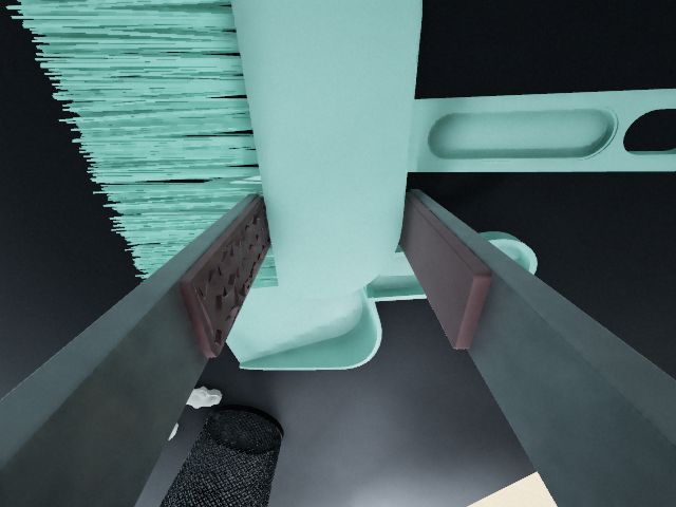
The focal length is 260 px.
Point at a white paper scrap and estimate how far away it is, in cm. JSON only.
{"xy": [195, 397], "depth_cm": 24.3}
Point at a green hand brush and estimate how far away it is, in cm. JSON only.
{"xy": [338, 213], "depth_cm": 8.7}
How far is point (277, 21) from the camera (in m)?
0.065
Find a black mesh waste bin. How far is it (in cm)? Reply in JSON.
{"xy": [229, 410], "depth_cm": 25.3}
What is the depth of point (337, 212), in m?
0.087
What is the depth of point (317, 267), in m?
0.098
